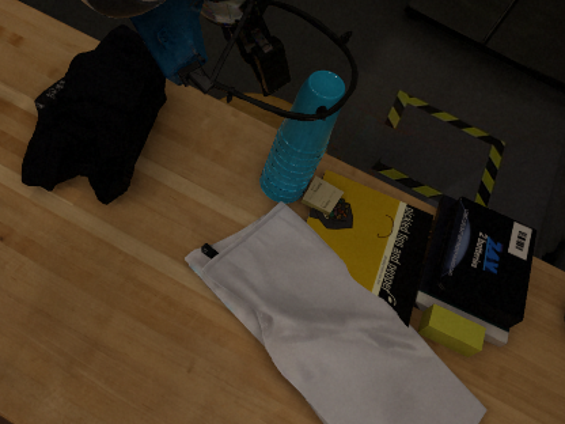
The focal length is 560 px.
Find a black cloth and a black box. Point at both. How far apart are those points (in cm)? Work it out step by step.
Black cloth: pixel (87, 110), depth: about 80.6 cm
Black box: pixel (492, 271), depth: about 81.6 cm
Gap in the image plane: about 62.7 cm
Depth gap = 81.6 - 80.6 = 1.0 cm
Total distance = sqrt(gap in the image plane^2 + depth gap^2) = sqrt(62.7^2 + 1.0^2) = 62.7 cm
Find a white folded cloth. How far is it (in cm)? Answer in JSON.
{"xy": [395, 394], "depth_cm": 73.5}
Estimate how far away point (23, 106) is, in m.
0.933
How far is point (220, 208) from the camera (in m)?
0.879
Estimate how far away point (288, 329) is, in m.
0.733
